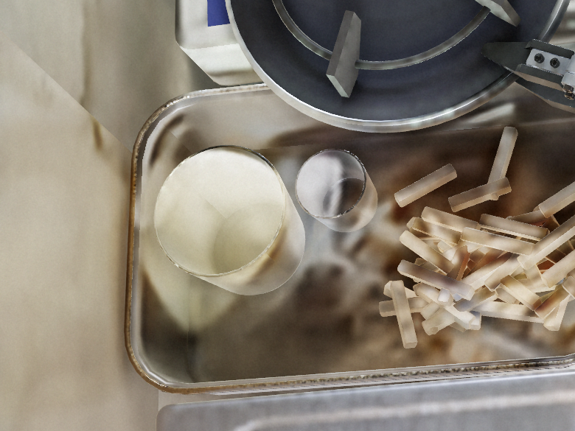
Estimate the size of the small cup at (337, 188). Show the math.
Actual span ≈ 5.2 cm
Edges: (302, 165), (375, 213)
Span in pixels = √((375 - 302)² + (213 - 165)²) = 87 px
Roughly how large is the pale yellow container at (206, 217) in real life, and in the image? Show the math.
Actual span ≈ 9.1 cm
Edges: (162, 186), (304, 248)
Span in pixels = √((304 - 162)² + (248 - 186)²) = 155 px
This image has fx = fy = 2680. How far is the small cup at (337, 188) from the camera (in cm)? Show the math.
Distance = focal length · actual span / span in pixels = 2680 · 5.2 / 87 = 160.2 cm
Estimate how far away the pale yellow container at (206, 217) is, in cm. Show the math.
Distance = focal length · actual span / span in pixels = 2680 · 9.1 / 155 = 157.3 cm
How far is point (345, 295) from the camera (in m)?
1.575
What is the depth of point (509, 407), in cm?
140.2
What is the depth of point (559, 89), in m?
1.446
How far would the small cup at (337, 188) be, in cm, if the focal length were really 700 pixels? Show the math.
Distance = focal length · actual span / span in pixels = 700 · 5.2 / 87 = 41.8 cm
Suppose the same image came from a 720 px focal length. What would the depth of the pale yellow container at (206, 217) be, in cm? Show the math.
Distance = focal length · actual span / span in pixels = 720 · 9.1 / 155 = 42.3 cm
